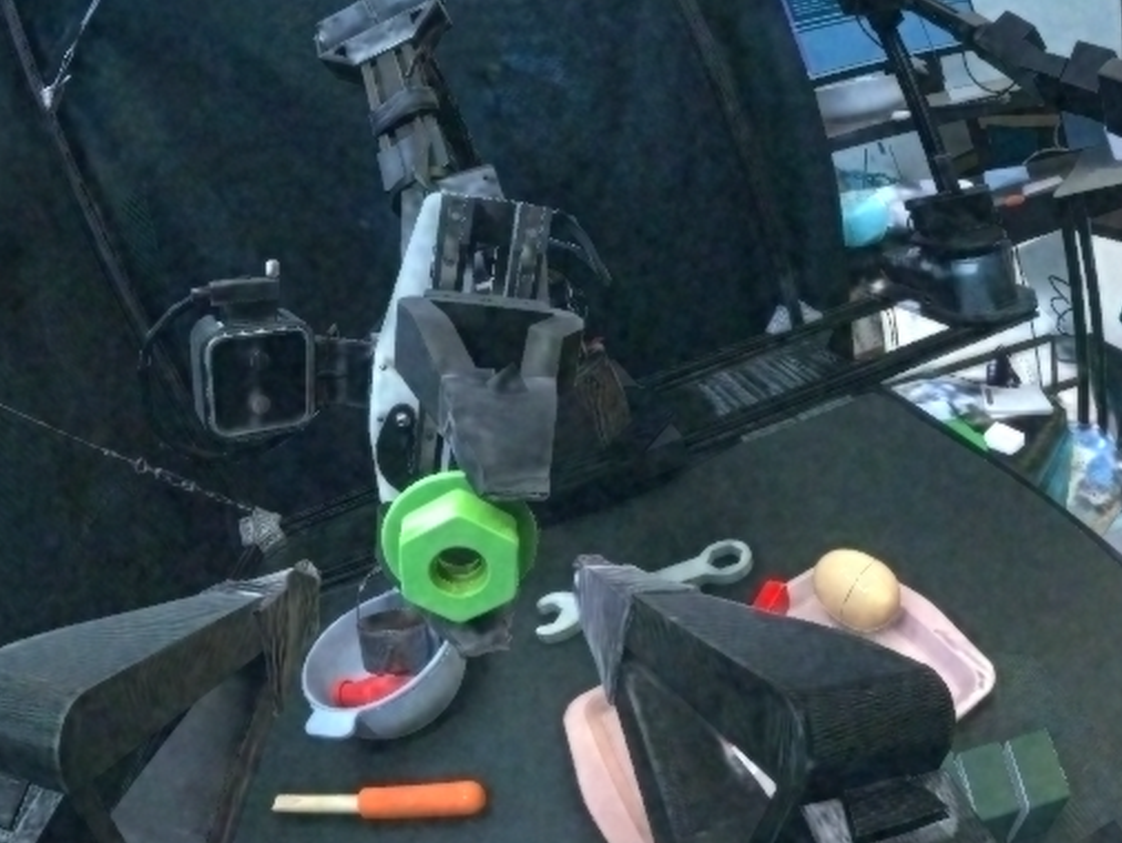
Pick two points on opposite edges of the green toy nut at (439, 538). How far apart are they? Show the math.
True span ~ 3.2 cm
Edges: (388, 514), (522, 578)
Span in the image = sqrt((522 - 388)**2 + (578 - 514)**2) = 148 px
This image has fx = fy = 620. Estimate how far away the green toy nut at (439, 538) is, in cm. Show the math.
Depth = focal length * true span / span in the image = 620 * 3.2 / 148 = 13.4 cm
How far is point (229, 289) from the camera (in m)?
0.21
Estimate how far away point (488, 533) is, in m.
0.12
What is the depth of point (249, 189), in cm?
61.9
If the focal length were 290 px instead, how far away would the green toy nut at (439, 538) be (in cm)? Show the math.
Depth = focal length * true span / span in the image = 290 * 3.2 / 148 = 6.3 cm
